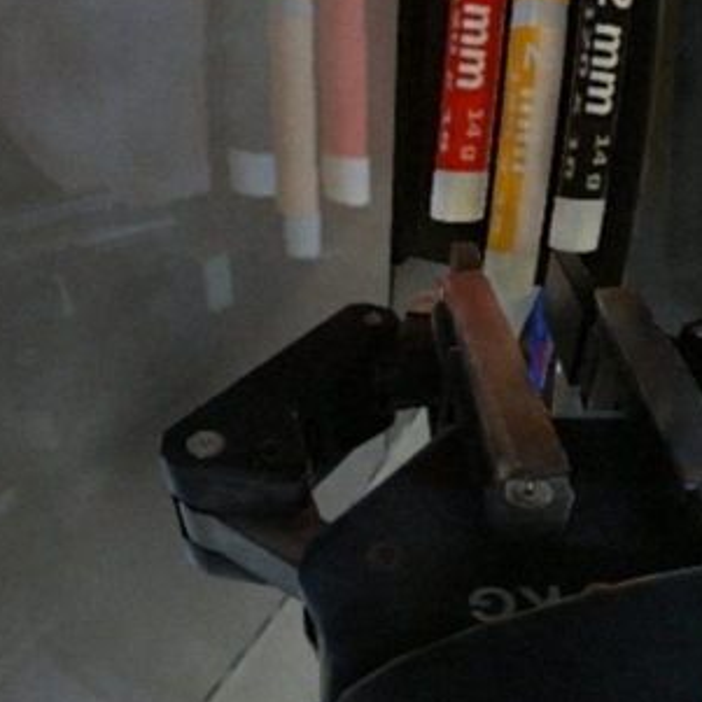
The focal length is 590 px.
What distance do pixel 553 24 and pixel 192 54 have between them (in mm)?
105

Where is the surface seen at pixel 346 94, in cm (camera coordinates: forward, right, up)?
(14.4, -0.2, 6.6)

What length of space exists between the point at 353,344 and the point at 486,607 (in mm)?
58

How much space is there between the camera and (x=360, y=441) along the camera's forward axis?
12.7cm

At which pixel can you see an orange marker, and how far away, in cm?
(514,187), 16.5 cm

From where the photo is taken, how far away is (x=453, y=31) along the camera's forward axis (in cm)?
15.2

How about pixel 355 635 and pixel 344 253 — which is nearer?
pixel 355 635

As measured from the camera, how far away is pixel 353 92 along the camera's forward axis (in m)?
0.147

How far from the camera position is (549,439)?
0.079 meters

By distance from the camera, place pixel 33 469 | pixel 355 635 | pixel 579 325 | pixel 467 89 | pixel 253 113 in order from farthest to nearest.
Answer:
1. pixel 467 89
2. pixel 579 325
3. pixel 253 113
4. pixel 33 469
5. pixel 355 635

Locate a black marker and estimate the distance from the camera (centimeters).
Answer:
(586, 164), 15.2 centimeters

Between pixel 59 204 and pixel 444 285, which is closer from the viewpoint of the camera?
pixel 59 204

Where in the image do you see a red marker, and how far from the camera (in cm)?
(462, 199), 17.7 cm

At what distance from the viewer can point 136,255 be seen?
9.5cm

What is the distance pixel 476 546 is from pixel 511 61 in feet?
0.436

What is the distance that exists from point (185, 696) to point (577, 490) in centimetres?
12.4

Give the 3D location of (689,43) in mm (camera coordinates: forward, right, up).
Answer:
(258, 189, 164)

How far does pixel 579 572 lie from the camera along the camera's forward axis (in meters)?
0.071

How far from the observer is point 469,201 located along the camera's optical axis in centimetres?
17.8

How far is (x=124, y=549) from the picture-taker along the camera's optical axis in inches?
4.33
